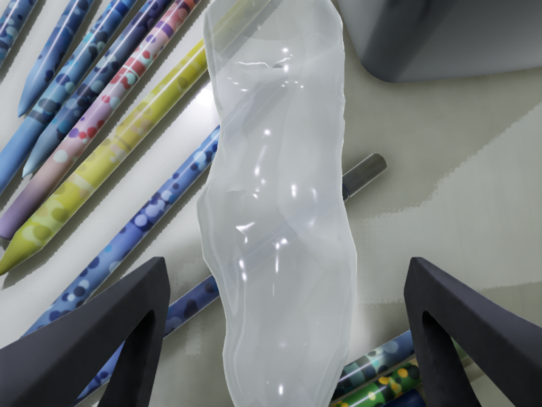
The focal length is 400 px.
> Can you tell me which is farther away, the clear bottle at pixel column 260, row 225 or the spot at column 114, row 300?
The clear bottle at pixel column 260, row 225.
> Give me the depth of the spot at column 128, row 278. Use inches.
Roughly 3.7 inches.
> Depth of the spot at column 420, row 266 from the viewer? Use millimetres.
Roughly 103 millimetres.
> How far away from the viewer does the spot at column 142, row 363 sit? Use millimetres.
Roughly 98 millimetres.
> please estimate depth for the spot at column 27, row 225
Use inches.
Roughly 5.4 inches.
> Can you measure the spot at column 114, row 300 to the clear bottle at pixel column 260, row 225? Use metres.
Roughly 0.044 metres.
